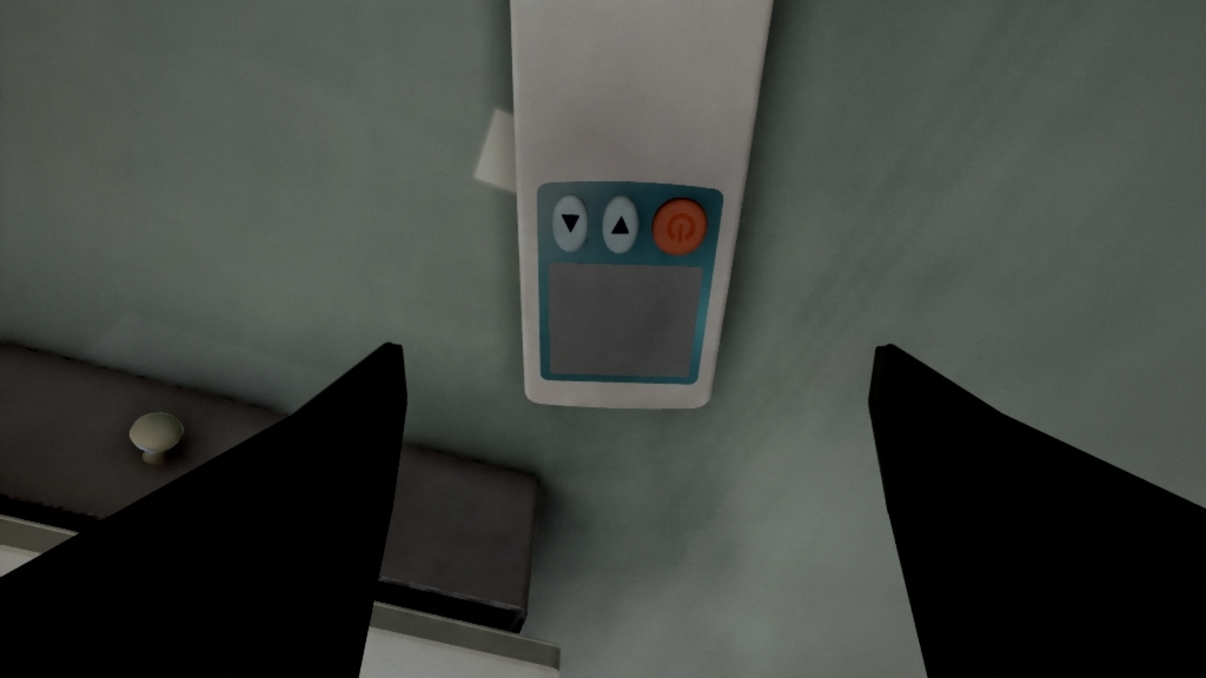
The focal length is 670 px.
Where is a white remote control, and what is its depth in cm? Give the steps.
Location: (658, 161)
Edges: (517, 204), (741, 204)
Apparent size = 741 − 517 = 224 px
Physical size ≈ 5.6 cm
Distance from the camera = focal length × physical size ÷ apparent size = 670 × 5.6 ÷ 224 = 16.7 cm
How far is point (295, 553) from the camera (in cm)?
8.0
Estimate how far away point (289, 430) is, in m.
0.09
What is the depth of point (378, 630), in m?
0.18
